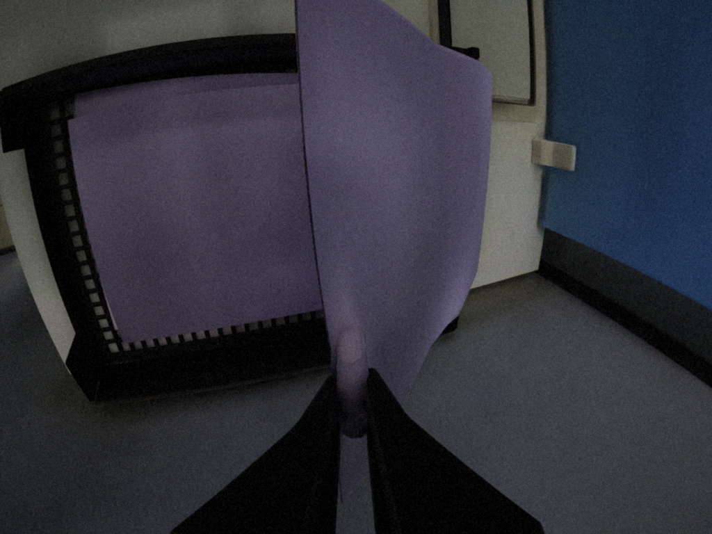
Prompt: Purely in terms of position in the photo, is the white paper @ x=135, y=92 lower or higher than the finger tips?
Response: higher

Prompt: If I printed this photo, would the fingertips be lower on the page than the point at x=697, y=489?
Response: no

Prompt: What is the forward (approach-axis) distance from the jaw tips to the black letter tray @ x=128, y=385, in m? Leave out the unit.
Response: 0.12

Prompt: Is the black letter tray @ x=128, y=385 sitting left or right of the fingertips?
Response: left

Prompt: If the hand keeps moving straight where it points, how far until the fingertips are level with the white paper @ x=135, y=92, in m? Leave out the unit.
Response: 0.17

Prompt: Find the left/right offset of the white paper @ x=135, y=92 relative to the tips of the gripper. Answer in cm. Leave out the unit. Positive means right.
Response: -17

